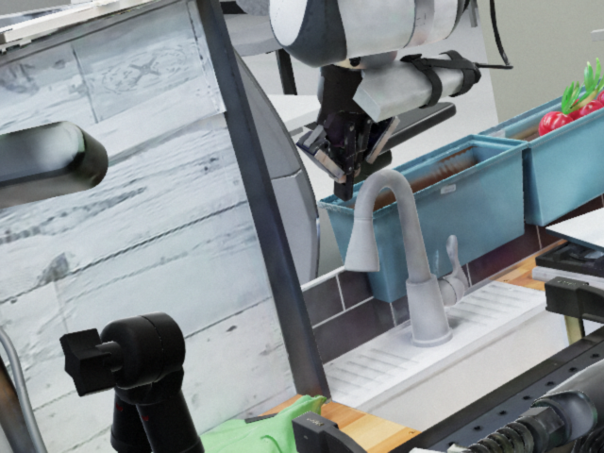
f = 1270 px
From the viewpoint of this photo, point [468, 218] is 5.0ft away.
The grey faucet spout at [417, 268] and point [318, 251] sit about 1.3ft from each other.
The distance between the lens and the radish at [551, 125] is 5.3ft.
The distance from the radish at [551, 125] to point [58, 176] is 3.5ft.
